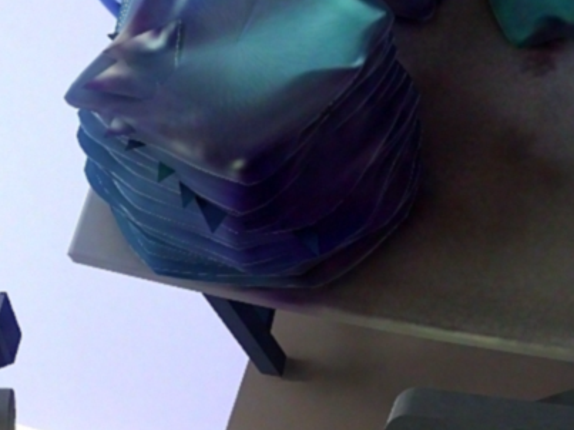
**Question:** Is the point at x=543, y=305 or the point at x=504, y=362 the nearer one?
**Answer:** point at x=543, y=305

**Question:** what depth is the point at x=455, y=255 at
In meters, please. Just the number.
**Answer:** 2.58

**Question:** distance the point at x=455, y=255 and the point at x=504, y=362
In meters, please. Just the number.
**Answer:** 0.74

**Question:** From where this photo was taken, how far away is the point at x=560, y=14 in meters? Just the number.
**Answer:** 2.59

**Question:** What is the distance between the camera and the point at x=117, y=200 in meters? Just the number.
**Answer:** 2.51

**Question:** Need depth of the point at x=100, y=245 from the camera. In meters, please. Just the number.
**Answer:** 2.65

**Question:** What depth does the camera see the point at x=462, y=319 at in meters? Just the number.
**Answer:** 2.56

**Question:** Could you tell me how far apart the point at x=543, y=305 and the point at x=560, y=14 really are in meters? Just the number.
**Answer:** 0.32

